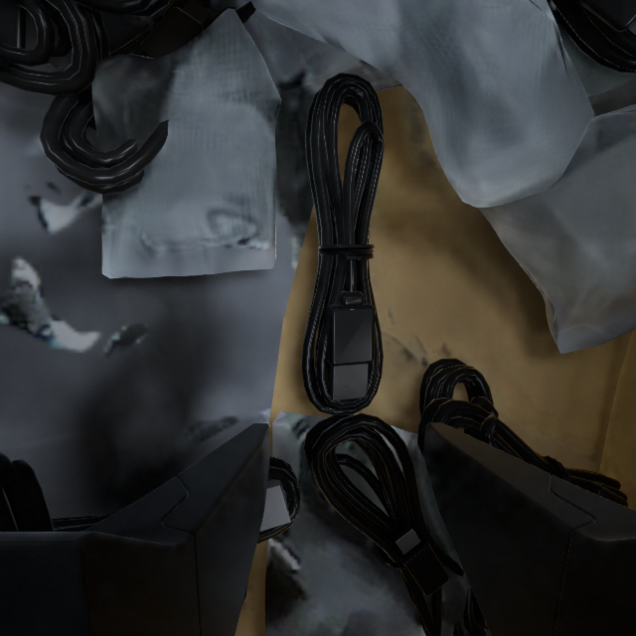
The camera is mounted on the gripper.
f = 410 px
Q1. Can you tell me which is farther away, the point at (x=55, y=181) or the point at (x=524, y=94)?
A1. point at (x=55, y=181)

Q2. farther from camera: the point at (x=353, y=28) or the point at (x=135, y=476)?
A2. point at (x=135, y=476)

Q3. Distance from the point at (x=524, y=94) to the cable hank located at (x=393, y=491) (metres)? Number only.
A3. 0.110

